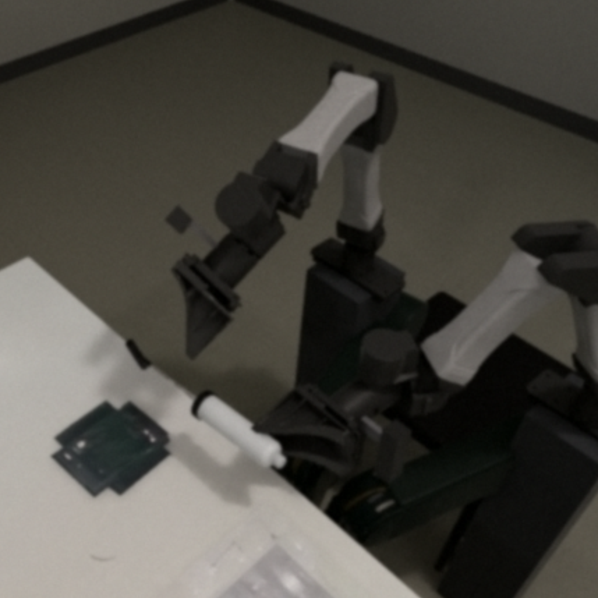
> Is the dark cross-shaped sheet at <131, 437> nearer than 0.6 m to the camera or not? (Y/N)
N
> Of point <559, 522> and point <474, 311>, which is a longer way from the camera?
point <559, 522>
> the depth at the air pump at <243, 441>?
0.866 m
> camera to point <211, 225> longer than camera to point <339, 233>? (Y/N)
Y
> What distance is point <593, 286> from the camera at?
0.865 m
> Any idea how far the air pump at <243, 441> is from the dark cross-shaped sheet at <131, 437>?
0.219 m
